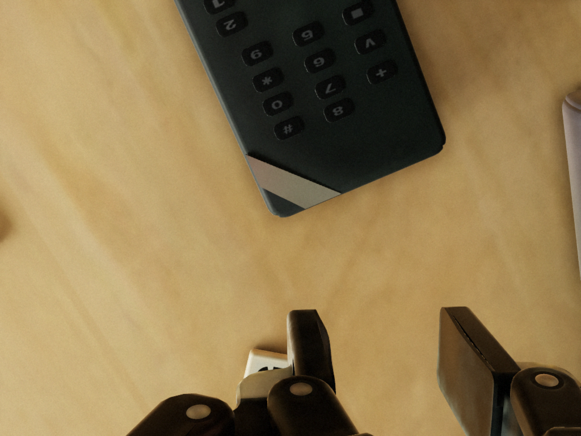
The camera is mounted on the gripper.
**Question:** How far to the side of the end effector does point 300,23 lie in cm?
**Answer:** Best guess: 1.7 cm left.

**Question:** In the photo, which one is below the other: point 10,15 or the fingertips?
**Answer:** The fingertips appear below point 10,15 in the photo.

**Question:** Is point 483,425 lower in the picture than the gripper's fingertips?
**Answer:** Yes.

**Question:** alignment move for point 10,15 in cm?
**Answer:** Roughly 10.1 cm left and 8.0 cm up.

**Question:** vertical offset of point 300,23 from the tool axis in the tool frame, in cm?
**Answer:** Shift 7.7 cm up.

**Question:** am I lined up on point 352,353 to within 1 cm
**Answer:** no

